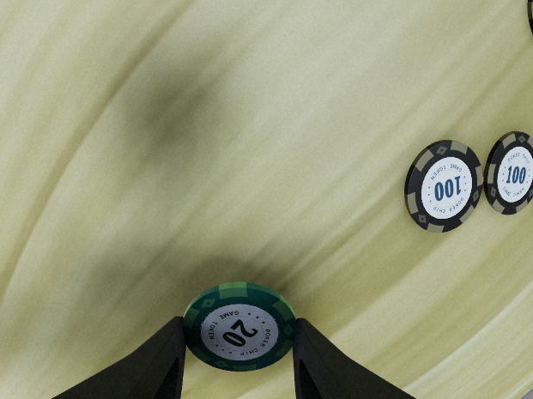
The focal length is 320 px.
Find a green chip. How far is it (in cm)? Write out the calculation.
Position in the image: (233, 324)
Edges: (182, 326), (296, 326)
Size in pixels = 296 − 182 = 114 px
Real size ≈ 3.9 cm
Depth = focal length × real size / size in pixels = 320 × 3.9 / 114 = 10.9 cm
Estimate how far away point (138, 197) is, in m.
0.120
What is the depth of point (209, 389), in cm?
17.1
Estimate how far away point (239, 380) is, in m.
0.166
